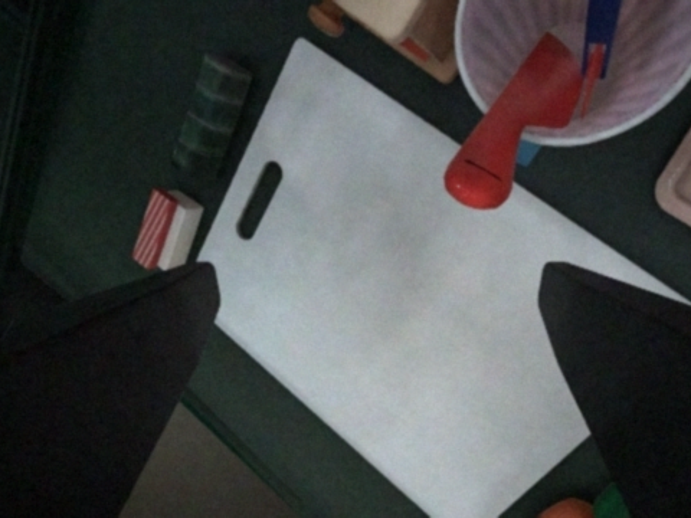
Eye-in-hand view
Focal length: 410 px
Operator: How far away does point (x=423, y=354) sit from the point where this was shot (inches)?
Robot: 13.3 in
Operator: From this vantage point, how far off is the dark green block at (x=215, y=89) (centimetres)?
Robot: 34.6 cm
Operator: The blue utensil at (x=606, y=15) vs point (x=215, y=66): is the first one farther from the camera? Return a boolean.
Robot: False
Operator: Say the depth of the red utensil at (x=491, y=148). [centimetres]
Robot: 14.9 cm
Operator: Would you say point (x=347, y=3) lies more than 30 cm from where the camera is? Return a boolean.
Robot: False
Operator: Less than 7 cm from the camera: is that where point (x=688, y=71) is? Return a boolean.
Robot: False
